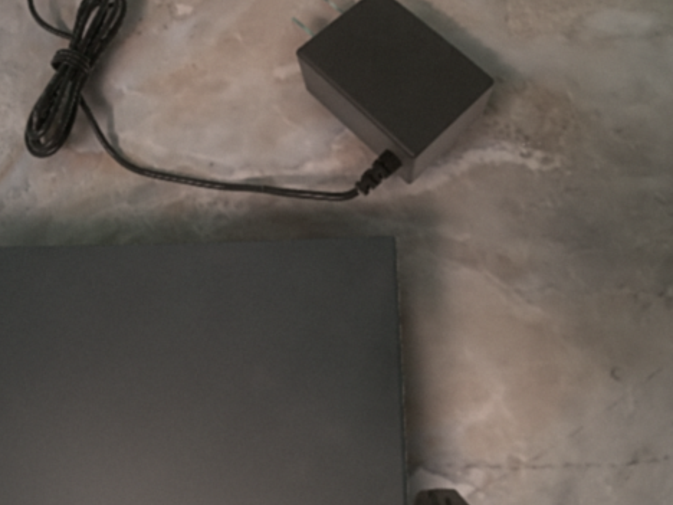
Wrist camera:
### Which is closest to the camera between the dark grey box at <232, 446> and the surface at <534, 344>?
dark grey box at <232, 446>

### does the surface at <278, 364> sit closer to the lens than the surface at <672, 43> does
yes

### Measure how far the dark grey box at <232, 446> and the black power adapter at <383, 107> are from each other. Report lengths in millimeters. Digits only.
97

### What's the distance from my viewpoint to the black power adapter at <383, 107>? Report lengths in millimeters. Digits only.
136

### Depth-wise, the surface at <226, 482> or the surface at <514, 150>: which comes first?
surface at <226, 482>

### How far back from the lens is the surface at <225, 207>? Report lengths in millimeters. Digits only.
162

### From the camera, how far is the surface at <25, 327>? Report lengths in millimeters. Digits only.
132

